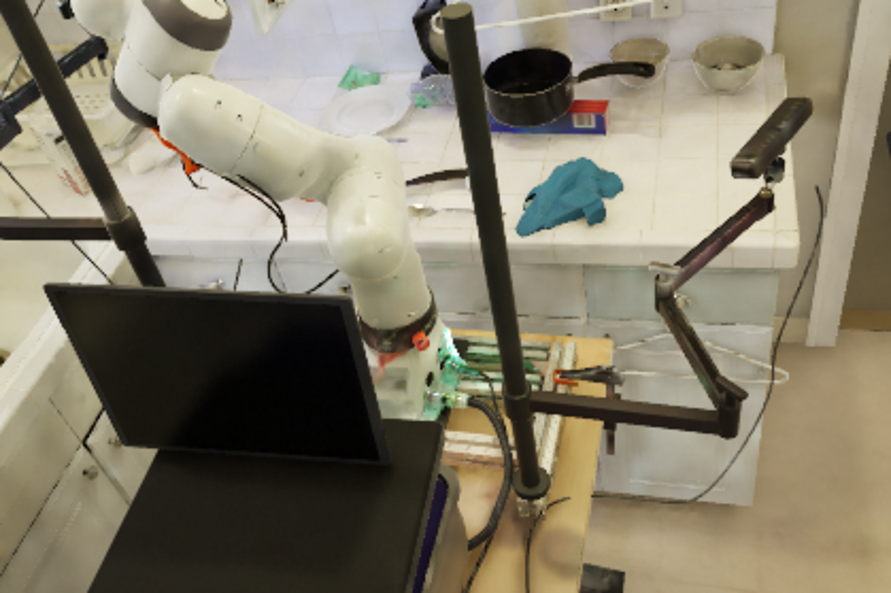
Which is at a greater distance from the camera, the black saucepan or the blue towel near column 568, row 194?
The black saucepan.
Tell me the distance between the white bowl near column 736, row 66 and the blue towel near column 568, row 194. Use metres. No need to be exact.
Around 0.6 m.
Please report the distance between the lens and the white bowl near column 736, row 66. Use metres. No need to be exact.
Around 1.9 m.
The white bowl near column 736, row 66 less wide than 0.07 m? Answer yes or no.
No.
